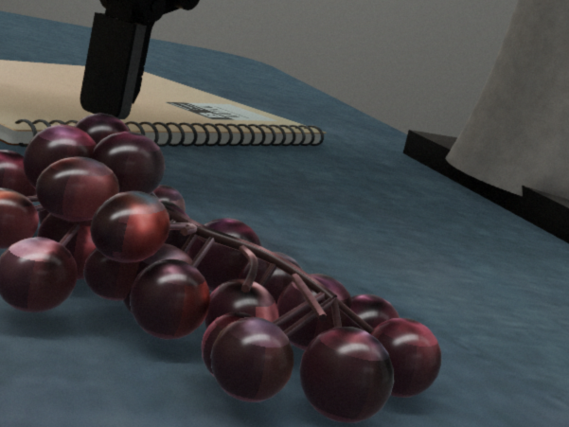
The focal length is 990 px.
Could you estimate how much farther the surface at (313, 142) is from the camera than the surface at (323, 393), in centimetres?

about 34cm

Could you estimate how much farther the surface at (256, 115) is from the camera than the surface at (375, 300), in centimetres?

about 31cm

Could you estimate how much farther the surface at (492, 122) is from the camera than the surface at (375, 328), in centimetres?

about 28cm

